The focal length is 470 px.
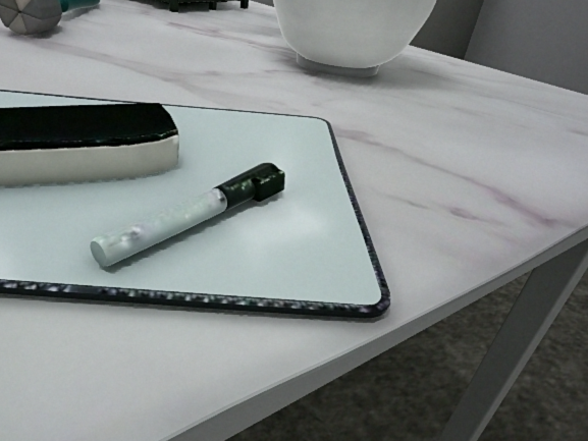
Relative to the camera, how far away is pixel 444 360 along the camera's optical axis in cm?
118.2

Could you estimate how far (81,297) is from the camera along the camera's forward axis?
0.544 ft

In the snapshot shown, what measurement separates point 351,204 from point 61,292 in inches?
6.08

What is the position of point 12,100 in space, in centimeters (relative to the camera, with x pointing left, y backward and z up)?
(20.3, -31.9, 8.7)

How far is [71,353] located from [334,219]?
14.1 centimetres

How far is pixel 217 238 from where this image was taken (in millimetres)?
210

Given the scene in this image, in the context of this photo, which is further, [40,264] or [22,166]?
[22,166]

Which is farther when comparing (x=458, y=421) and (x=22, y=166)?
(x=458, y=421)

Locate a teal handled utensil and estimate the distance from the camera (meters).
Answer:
[16, 14], 0.488 meters

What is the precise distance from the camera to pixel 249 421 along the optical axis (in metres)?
0.161

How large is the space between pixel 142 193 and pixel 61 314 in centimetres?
8.9

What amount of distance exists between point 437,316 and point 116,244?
0.492 ft

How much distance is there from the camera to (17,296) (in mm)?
164

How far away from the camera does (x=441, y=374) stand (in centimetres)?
113.9

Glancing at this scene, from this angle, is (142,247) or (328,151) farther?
(328,151)

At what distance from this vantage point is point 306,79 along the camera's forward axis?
49.4 cm

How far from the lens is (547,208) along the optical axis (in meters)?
0.304

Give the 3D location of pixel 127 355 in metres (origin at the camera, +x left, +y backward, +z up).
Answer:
(0.056, -0.150, -0.046)

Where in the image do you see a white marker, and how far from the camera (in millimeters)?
[115,251], 175 millimeters
